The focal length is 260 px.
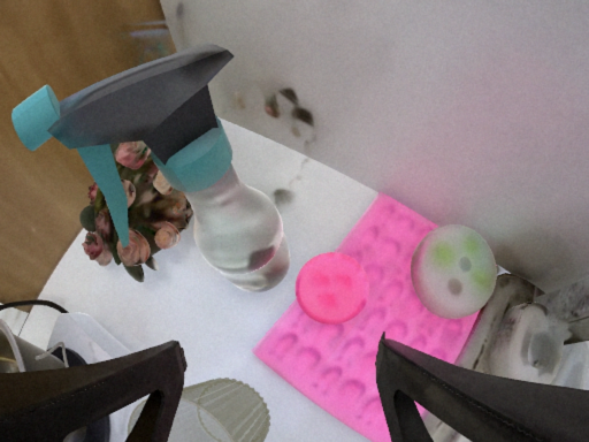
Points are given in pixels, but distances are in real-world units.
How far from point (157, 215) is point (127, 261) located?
4.5 cm

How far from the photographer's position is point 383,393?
64mm

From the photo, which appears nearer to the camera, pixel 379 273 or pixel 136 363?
pixel 136 363

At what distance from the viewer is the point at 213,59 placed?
63mm

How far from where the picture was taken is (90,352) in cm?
13.4

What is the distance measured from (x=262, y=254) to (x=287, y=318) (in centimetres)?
6.8

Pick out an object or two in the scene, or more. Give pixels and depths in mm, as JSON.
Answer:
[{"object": "white green round mold", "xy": [464, 289], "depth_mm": 154}, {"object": "spray bottle", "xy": [244, 230], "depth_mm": 126}, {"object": "small pink mold", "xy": [320, 280], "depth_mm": 184}]

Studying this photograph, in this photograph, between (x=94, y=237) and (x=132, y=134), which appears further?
(x=94, y=237)

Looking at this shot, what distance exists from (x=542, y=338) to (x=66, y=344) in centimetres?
39.4

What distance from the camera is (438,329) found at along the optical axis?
16.5 centimetres

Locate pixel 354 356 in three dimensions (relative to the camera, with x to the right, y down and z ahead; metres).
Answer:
(0.043, 0.097, 0.164)

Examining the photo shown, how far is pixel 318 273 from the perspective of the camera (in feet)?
0.613

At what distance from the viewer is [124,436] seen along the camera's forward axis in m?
0.107

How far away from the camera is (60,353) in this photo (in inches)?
4.94

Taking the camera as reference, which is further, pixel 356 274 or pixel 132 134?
pixel 356 274

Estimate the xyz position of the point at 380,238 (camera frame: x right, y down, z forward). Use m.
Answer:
(0.072, 0.015, 0.207)

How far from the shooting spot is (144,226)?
18.2 centimetres

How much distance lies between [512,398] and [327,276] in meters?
0.162
